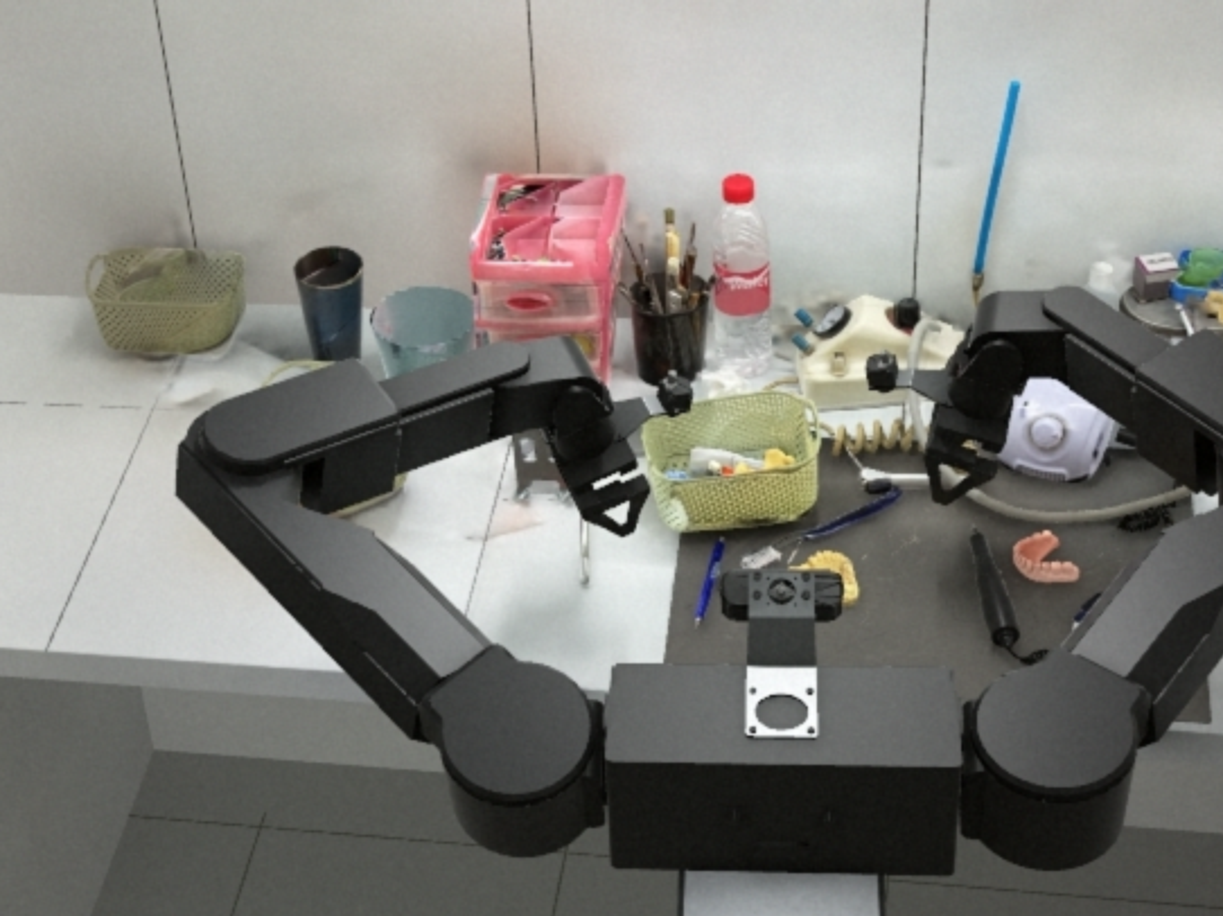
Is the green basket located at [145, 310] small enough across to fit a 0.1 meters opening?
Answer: nope
